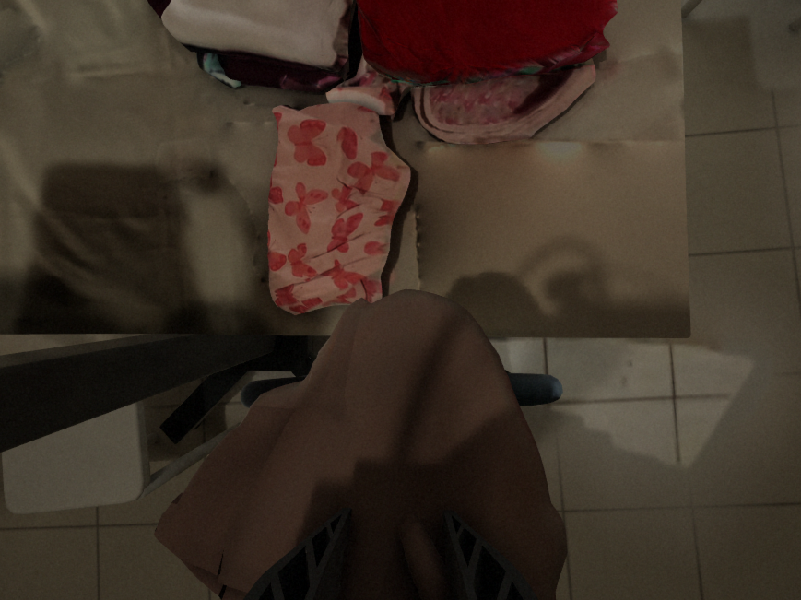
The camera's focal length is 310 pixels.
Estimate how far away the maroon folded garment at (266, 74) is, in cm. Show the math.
Actual size ≈ 16.8 cm
Edges: (222, 68), (334, 84)
Size in the image = √((334 − 222)² + (84 − 68)²) = 113 px
Distance = focal length × actual size ÷ size in the image = 310 × 16.8 ÷ 113 = 46.1 cm
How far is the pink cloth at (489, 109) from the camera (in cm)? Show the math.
Actual size ≈ 21.5 cm
Edges: (419, 121), (579, 95)
Size in the image = √((579 − 419)² + (121 − 95)²) = 162 px
Distance = focal length × actual size ÷ size in the image = 310 × 21.5 ÷ 162 = 41.1 cm
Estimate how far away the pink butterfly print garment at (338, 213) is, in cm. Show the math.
Actual size ≈ 25.7 cm
Edges: (336, 304), (341, 102)
Size in the image = √((341 − 336)² + (304 − 102)²) = 202 px
Distance = focal length × actual size ÷ size in the image = 310 × 25.7 ÷ 202 = 39.4 cm
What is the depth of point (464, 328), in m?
0.146
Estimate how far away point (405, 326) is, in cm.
14.5
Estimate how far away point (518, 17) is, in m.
0.318
